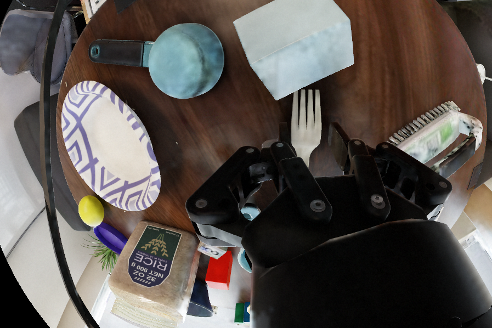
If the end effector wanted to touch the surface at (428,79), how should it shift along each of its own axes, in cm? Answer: right by 12.7 centimetres, then up by 5.4 centimetres, then forward by 1.0 centimetres
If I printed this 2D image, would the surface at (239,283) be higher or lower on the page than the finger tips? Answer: lower
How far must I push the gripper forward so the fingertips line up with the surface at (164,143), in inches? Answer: 0.4 inches
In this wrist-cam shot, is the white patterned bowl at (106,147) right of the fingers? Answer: no
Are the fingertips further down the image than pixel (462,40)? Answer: yes
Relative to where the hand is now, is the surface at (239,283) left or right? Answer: left
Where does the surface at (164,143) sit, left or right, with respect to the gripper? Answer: left
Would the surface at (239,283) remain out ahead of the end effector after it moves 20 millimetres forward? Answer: no
